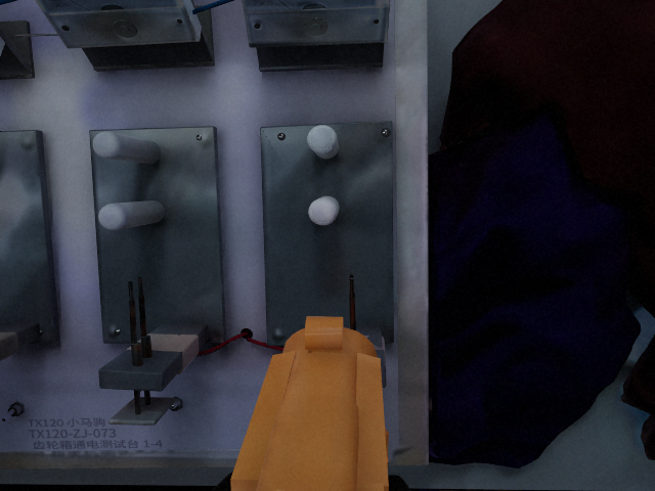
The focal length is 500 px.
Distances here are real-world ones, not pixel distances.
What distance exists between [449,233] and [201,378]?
16.7 centimetres

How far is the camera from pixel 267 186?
27.2 cm

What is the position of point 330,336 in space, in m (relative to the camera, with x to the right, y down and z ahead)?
(0.001, 0.020, 0.113)

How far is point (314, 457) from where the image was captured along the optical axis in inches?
3.13

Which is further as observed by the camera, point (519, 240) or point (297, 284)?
point (519, 240)

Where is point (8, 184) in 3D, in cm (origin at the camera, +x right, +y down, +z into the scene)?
(-17.8, -3.4, 27.9)

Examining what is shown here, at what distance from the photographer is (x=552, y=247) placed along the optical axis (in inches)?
11.78

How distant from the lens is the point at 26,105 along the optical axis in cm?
28.2

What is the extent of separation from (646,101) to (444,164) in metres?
0.110

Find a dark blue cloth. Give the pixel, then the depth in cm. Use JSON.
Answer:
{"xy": [542, 305], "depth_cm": 32.1}

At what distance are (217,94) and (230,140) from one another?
0.026 metres

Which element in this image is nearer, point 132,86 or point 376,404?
point 376,404

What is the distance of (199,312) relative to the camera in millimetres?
281

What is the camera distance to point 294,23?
0.748 ft

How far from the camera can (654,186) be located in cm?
28.5

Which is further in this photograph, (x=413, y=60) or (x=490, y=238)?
(x=490, y=238)

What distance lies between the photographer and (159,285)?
28.1cm

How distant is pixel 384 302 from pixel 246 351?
0.086 meters
